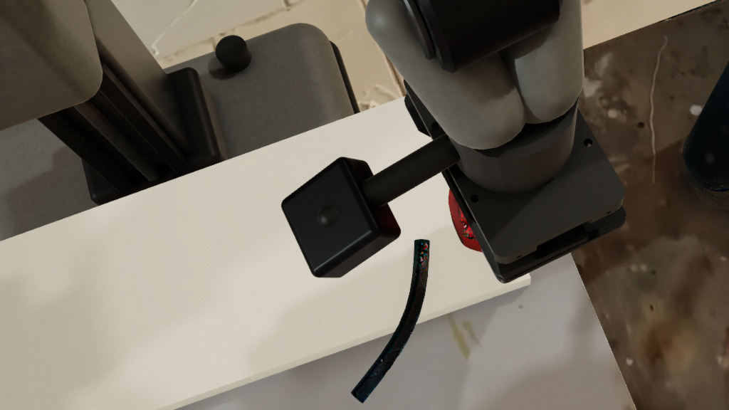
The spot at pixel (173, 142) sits 117.0 cm from the camera.
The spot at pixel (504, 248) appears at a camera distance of 47.2 cm.
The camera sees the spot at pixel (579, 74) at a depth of 42.6 cm.
